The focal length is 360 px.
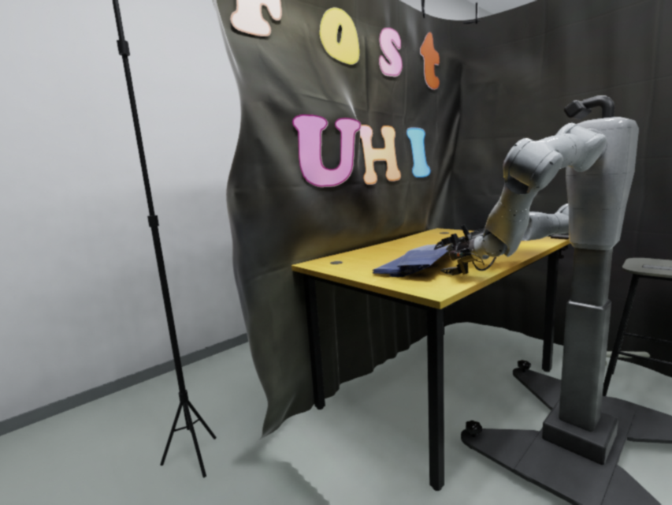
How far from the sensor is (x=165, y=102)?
2.143 metres

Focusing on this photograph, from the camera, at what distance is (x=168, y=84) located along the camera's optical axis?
2.143 metres

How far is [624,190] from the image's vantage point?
3.710ft

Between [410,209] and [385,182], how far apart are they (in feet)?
0.841

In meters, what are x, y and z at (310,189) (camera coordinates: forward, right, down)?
(1.631, -0.110, -0.281)

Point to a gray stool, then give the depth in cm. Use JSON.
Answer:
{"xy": [654, 272], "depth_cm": 150.9}

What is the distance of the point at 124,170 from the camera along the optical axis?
2049mm

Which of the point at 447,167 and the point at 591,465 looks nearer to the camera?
the point at 591,465

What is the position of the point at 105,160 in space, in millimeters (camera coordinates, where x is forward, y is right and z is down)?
(1985, -1233, -492)

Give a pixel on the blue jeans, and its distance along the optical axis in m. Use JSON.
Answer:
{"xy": [416, 263], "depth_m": 1.308}

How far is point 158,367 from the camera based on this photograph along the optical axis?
2277 mm

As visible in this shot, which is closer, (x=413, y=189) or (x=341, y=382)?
(x=341, y=382)

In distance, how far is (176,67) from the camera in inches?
85.06

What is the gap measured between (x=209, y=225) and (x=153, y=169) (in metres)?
0.463

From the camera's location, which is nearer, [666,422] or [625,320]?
[666,422]

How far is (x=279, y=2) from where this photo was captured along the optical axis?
1.476 meters

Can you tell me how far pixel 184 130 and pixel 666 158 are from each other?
2.597 metres

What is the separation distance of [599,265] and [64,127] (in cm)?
244.2

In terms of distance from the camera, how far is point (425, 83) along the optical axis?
2.193m
